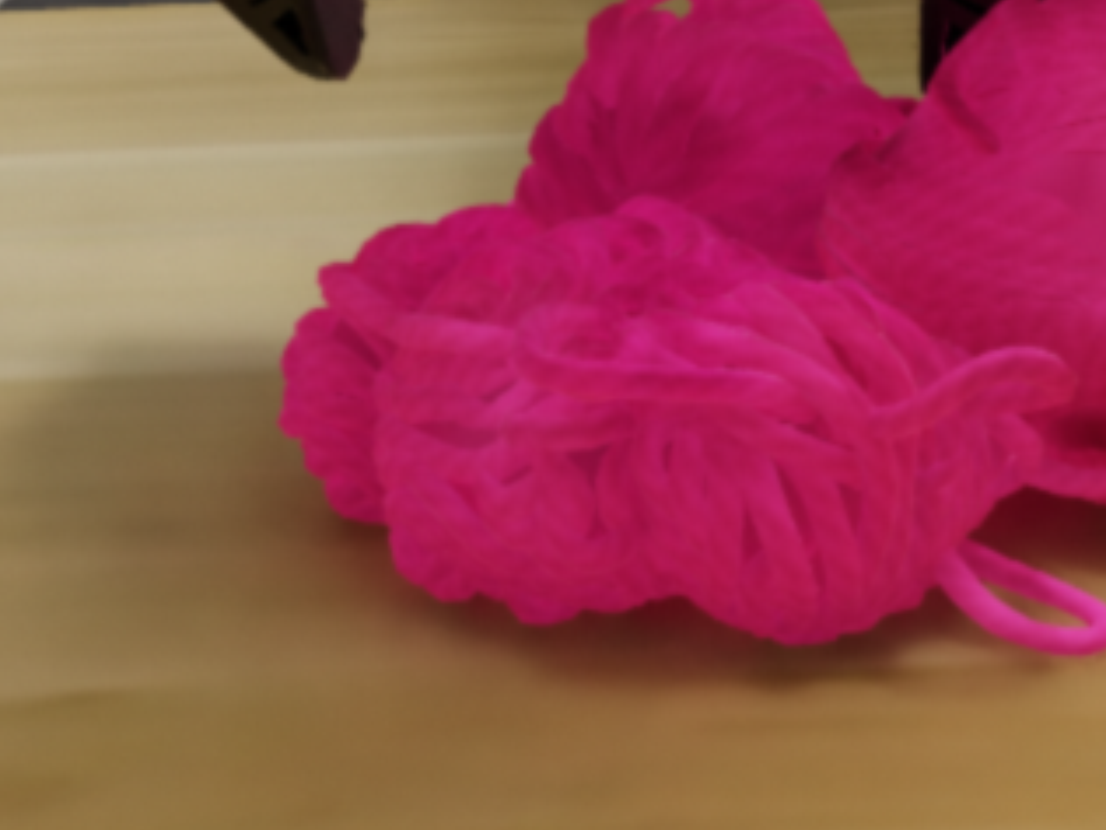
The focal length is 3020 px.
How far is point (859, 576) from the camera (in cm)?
22.8
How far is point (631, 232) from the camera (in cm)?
24.6
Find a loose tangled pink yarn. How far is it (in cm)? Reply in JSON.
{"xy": [470, 393], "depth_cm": 23.7}
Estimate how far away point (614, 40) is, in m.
0.277
